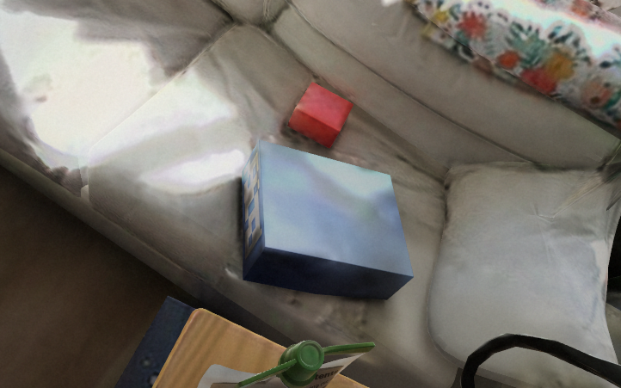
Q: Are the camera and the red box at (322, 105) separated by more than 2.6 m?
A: No
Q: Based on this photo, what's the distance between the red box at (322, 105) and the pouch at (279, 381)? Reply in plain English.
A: The real-world distance between the red box at (322, 105) and the pouch at (279, 381) is approximately 1.034 m.
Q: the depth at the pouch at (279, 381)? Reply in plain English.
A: Seen from the camera, the pouch at (279, 381) lies at a depth of 0.237 m.
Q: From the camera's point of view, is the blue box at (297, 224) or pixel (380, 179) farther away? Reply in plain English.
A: Out of pixel (380, 179) and the blue box at (297, 224), the one further from the camera is pixel (380, 179).
